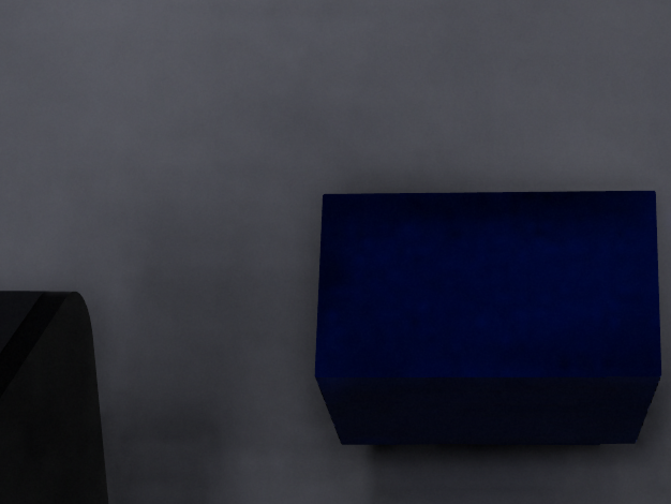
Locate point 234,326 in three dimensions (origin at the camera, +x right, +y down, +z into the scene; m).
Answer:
(-0.008, 0.006, 0.121)

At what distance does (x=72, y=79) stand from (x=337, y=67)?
0.02m

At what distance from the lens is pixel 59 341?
0.09 metres

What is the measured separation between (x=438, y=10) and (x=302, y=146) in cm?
1.7

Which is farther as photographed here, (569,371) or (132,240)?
(132,240)

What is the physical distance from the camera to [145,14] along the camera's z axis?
13.2 centimetres

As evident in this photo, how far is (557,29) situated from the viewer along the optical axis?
5.04 inches

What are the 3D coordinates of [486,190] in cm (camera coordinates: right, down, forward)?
(1.2, -0.5, 12.3)

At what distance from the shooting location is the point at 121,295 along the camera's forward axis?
123mm

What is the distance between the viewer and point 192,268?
0.12m

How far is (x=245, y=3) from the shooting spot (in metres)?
0.13

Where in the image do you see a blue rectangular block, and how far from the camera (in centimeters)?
(561, 275), 9.3 centimeters

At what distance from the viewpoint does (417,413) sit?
3.93 inches

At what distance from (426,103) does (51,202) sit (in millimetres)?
31

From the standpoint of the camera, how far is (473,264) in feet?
0.31

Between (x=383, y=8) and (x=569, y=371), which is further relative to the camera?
(x=383, y=8)
